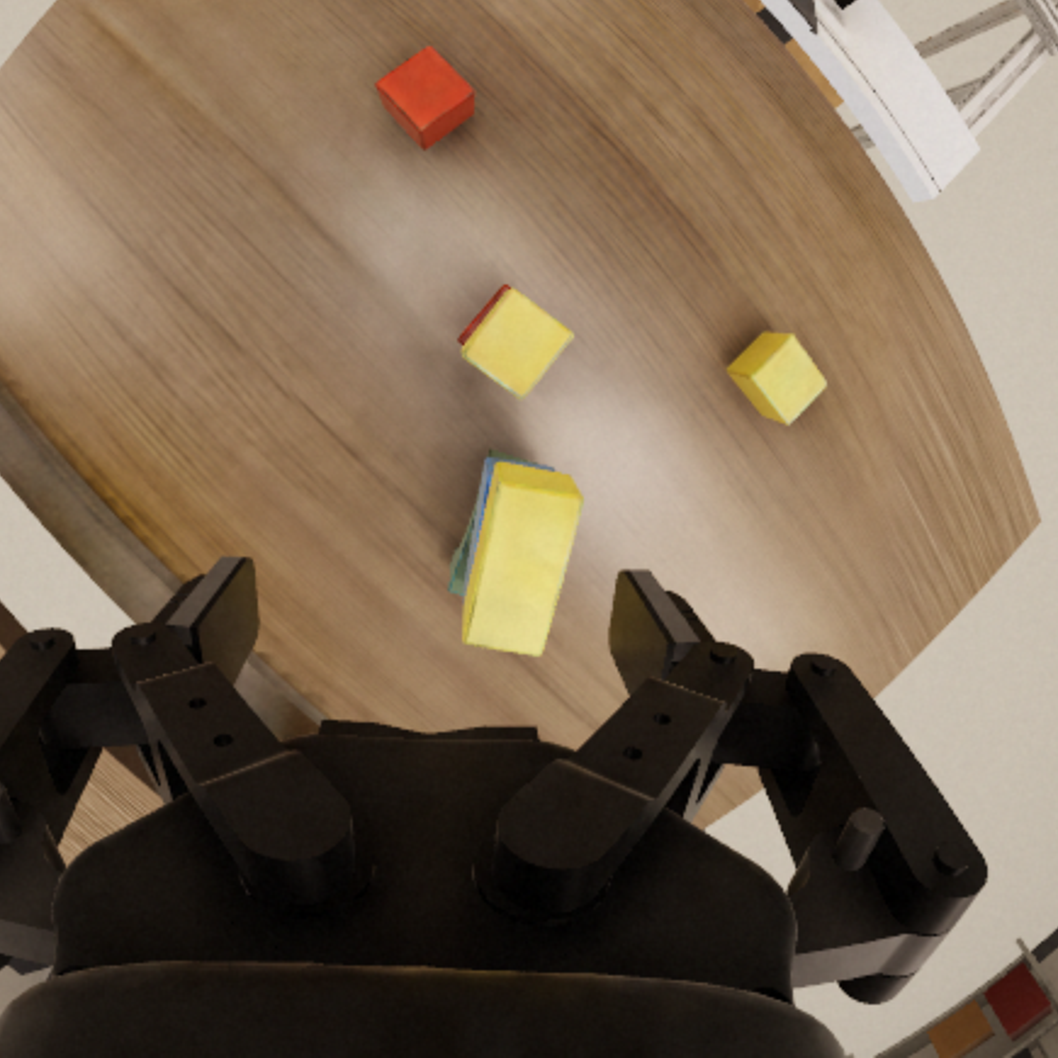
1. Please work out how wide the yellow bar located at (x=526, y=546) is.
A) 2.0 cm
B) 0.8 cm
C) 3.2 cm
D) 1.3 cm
C
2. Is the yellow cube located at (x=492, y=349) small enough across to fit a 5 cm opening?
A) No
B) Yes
B
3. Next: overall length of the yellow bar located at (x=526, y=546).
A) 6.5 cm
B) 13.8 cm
A
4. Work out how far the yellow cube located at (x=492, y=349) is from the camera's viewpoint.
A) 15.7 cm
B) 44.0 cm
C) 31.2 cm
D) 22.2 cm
D
